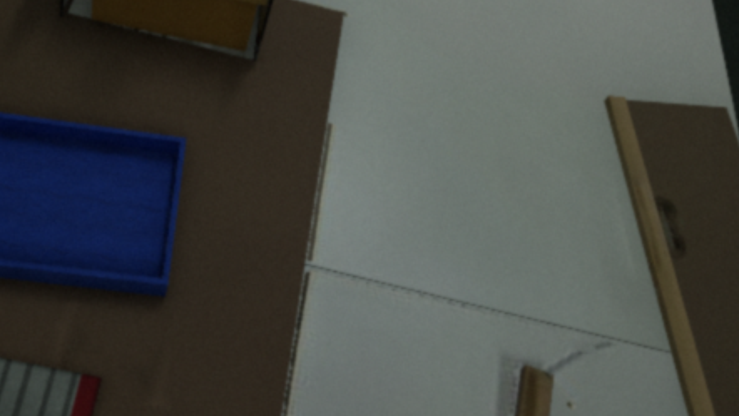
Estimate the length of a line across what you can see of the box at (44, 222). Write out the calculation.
Real size ≈ 22.7 cm
Opposite edges: (37, 282), (57, 120)
Size in pixels = √((57 − 37)² + (282 − 120)²) = 163 px
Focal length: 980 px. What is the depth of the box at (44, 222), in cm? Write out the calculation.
Depth = focal length × real size ÷ size in pixels = 980 × 22.7 ÷ 163 = 136.5 cm
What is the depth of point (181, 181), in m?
1.374
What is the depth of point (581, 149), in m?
1.546
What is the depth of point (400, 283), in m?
1.353
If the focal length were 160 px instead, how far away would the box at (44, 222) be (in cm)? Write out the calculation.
Depth = focal length × real size ÷ size in pixels = 160 × 22.7 ÷ 163 = 22.3 cm
